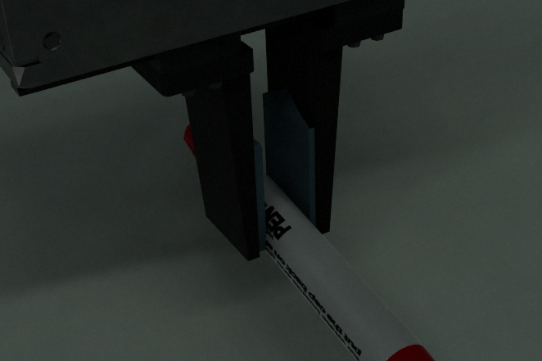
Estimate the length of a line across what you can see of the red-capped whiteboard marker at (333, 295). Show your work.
True size ≈ 1.6 cm
Edges: (316, 311), (358, 274)
Size in pixels = √((358 - 316)² + (311 - 274)²) = 56 px
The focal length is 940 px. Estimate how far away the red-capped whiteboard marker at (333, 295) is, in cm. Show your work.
Distance = focal length × true size / size in pixels = 940 × 1.6 / 56 = 26.9 cm
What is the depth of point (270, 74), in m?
0.297
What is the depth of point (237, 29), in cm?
24.2
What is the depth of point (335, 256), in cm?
27.8
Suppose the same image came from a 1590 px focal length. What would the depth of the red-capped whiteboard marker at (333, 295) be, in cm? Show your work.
Distance = focal length × true size / size in pixels = 1590 × 1.6 / 56 = 45.4 cm
